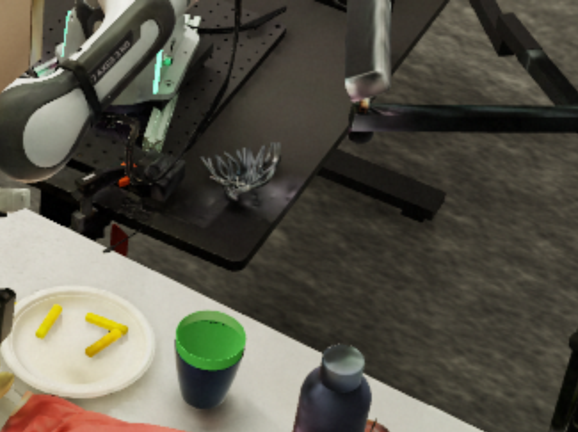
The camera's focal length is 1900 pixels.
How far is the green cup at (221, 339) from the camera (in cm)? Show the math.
True size ≈ 7.9 cm
Edge pixels: (176, 339), (246, 339)
Size in the image = 246 - 176 = 70 px
Depth = focal length × true size / size in the image = 1900 × 7.9 / 70 = 214.4 cm
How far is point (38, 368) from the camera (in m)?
2.170
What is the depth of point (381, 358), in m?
3.448
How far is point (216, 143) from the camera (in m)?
2.698
